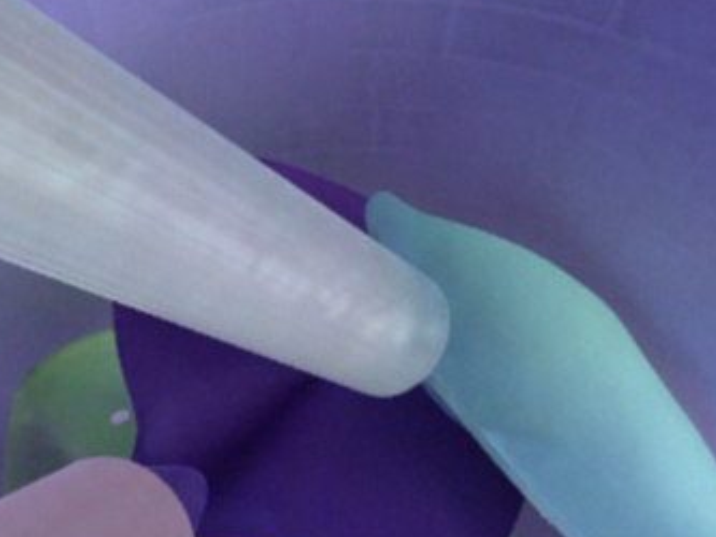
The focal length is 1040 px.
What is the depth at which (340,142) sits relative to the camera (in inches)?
7.20

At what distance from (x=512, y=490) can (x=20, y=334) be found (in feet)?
0.298

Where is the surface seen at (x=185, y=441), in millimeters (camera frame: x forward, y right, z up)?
(115, -19, -19)

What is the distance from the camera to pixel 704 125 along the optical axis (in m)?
0.157

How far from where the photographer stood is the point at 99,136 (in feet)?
0.268

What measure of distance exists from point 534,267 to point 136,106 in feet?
0.361

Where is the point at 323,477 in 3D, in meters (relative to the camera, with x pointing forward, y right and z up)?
(0.123, -0.004, -0.025)

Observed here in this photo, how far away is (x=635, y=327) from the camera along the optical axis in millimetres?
204

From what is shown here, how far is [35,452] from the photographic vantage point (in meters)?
0.144

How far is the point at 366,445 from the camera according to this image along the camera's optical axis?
0.134m

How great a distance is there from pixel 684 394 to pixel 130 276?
0.463 ft

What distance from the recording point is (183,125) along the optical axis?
9.0 cm

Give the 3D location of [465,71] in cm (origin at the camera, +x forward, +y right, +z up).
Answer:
(16.5, 1.7, 3.1)

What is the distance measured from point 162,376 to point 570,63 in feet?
0.267

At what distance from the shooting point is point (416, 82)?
0.169 metres

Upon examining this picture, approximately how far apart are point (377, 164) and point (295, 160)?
1.5cm

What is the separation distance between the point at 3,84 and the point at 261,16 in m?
0.080

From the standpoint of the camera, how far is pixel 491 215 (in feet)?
0.655
